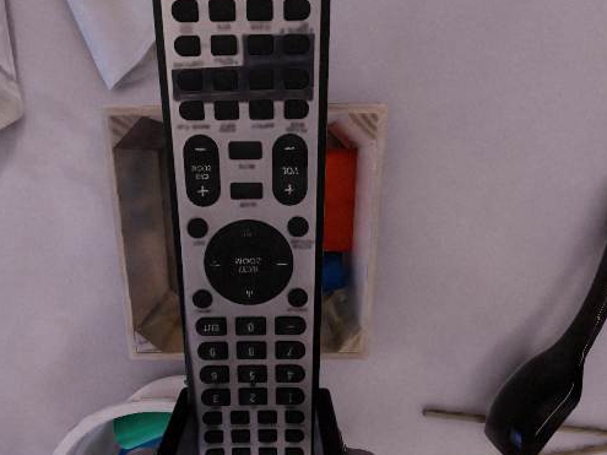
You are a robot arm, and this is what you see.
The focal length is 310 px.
Which would the camera see as farther away: point <502, 20> or point <122, 256>?
Answer:
point <502, 20>
is point <47, 357> more distant from the lens than point <596, 372>
Answer:
no
Judging from the image, how far is point <456, 98> from point <47, 357> in cm?
Answer:
34.7 cm
Can you tell how far point <456, 98> is from the camera in cm?
Answer:
21.2 cm
What's the camera's distance to point <395, 201> in cm?
Answer:
22.2 cm
Can you tell how far point <408, 341> is from the camera in cm?
Answer:
24.5 cm
Give the 3D distance separating point <395, 201> and point <596, 372>. [cm]
Answer:
21.2 cm
